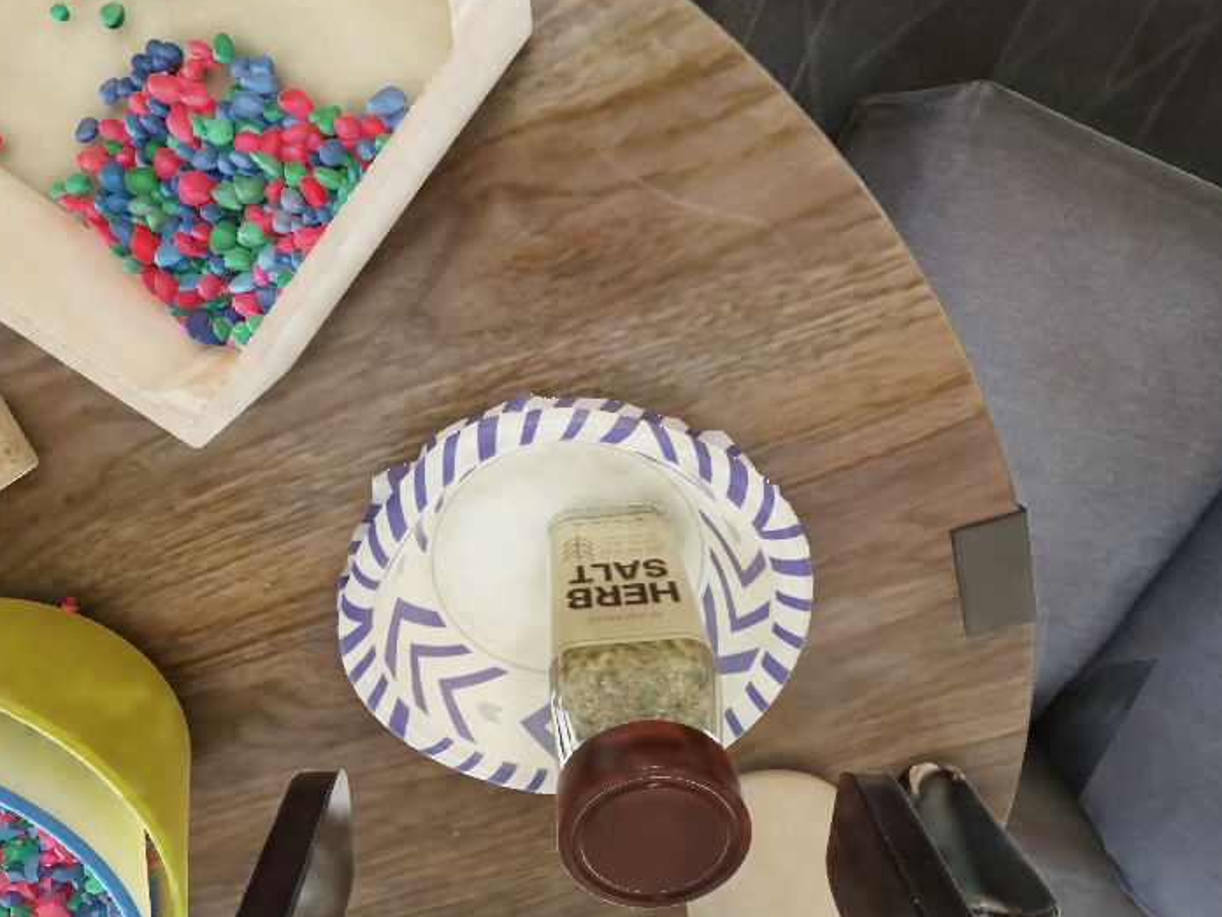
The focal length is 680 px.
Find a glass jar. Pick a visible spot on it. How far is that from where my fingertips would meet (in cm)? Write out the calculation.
Where the fingertips would meet: at (587, 770), depth ≈ 10.6 cm
Glass jar: at (618, 580), depth ≈ 19.8 cm
Ahead = object depth - fingertip depth = 19.8 - 10.6 = 9.2 cm
Right of the fingertips ≈ 1.5 cm
Down from the fingertips ≈ -0.1 cm
Distance = √(ahead² + right² + down²) = √(9.2² + 1.5² + (-0.1)²) = 9.3 cm
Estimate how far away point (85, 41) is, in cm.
18.9
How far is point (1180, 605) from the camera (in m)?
0.989
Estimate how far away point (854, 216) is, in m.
0.212
